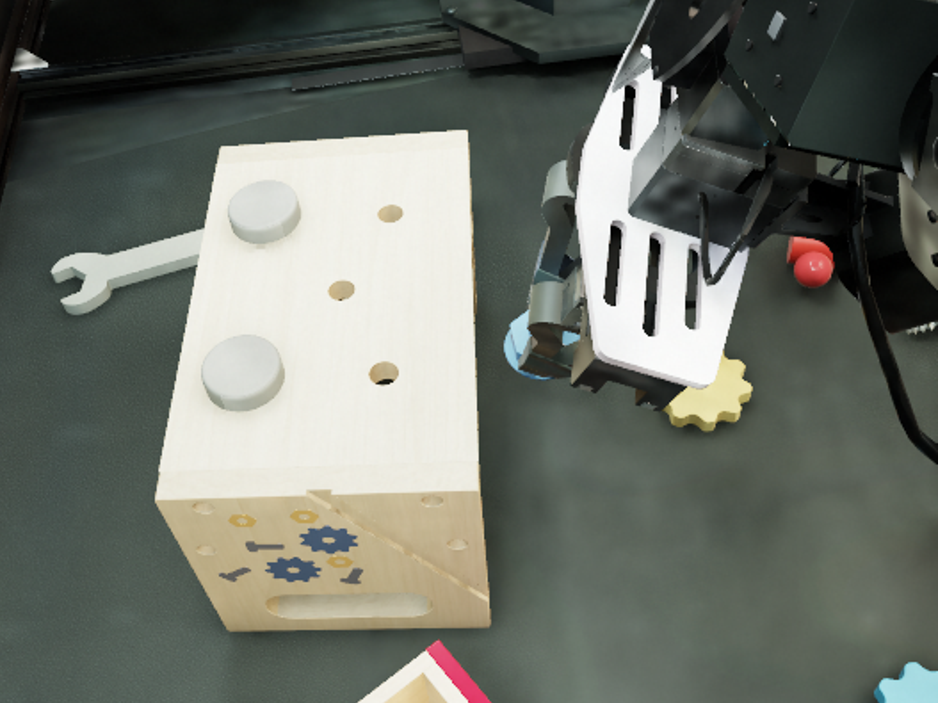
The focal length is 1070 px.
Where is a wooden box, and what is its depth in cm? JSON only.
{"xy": [344, 547], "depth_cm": 43.9}
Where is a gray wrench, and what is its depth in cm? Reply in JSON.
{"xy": [132, 260], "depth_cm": 67.0}
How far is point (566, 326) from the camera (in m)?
0.41
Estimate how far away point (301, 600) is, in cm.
50.3
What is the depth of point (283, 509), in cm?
41.6
